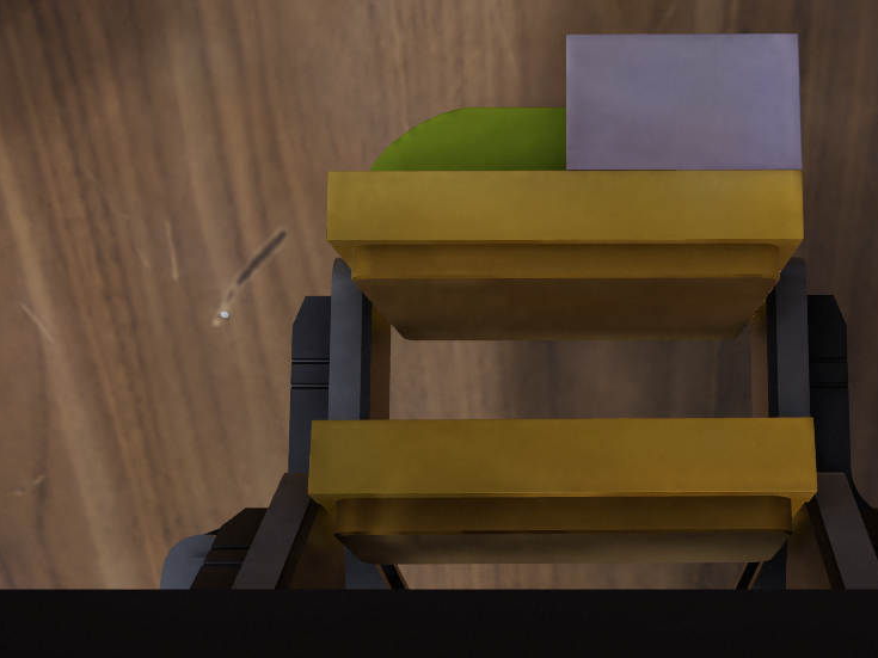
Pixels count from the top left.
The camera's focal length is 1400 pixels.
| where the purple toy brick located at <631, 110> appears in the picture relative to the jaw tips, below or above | above |
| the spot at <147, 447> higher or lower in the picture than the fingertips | higher |
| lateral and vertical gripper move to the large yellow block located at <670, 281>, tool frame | right 0.015 m, up 0.035 m |
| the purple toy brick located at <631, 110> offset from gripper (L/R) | right 0.009 m |
